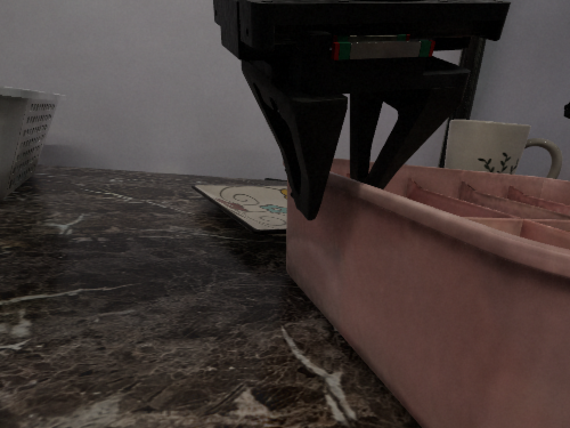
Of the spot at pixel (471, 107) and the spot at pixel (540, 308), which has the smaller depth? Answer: the spot at pixel (540, 308)
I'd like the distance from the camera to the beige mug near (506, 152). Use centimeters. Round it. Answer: 48cm
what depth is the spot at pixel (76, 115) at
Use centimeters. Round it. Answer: 65cm
